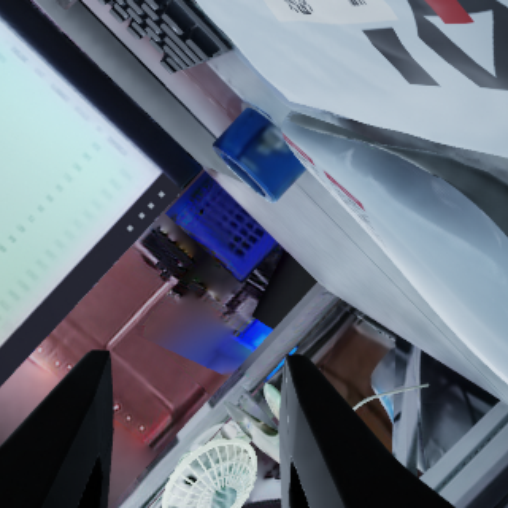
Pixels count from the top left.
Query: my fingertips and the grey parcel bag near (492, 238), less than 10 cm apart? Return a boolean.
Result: false
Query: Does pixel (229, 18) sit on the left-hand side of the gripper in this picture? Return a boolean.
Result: false
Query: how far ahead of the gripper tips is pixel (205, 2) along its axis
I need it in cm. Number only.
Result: 34.2
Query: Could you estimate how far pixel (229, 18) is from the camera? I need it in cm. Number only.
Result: 41.7
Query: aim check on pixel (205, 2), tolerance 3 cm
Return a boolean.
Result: false
